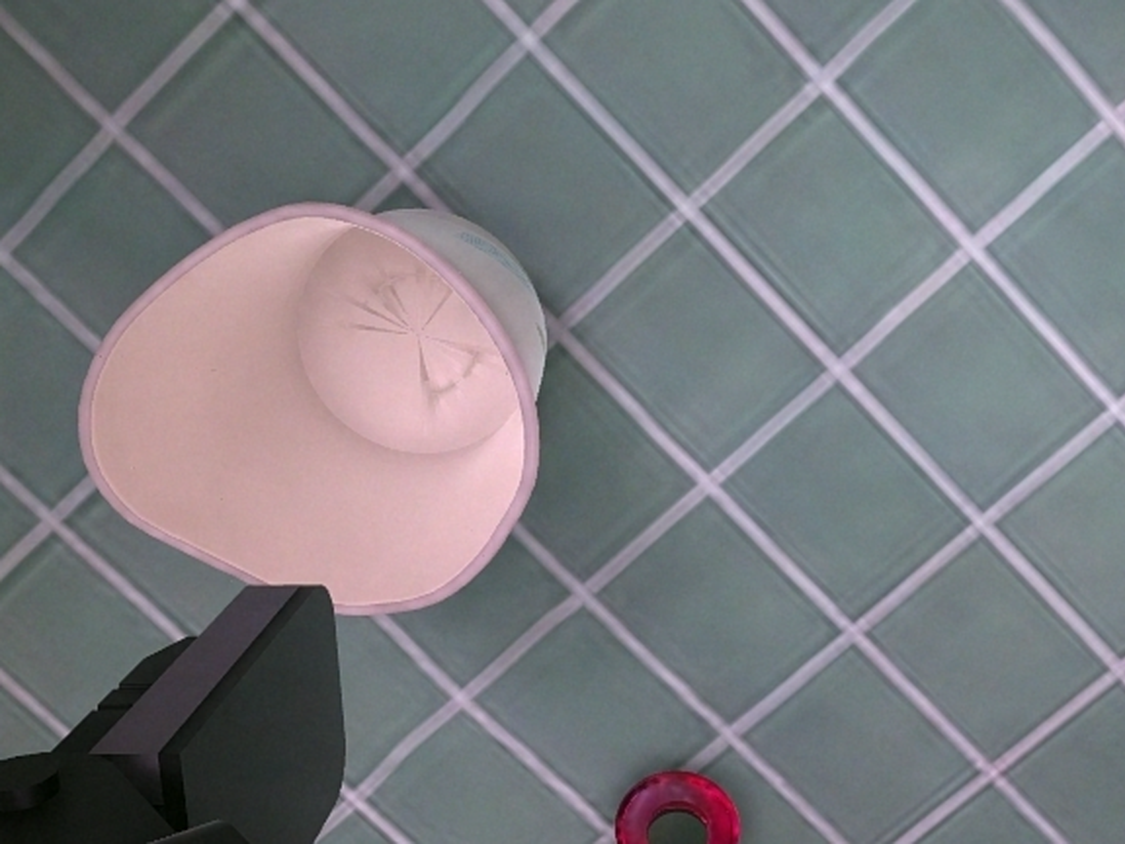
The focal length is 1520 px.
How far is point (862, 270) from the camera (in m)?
0.325
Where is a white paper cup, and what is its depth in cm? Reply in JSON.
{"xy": [315, 393], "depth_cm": 32.7}
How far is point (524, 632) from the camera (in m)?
0.347
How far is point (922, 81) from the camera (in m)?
0.315
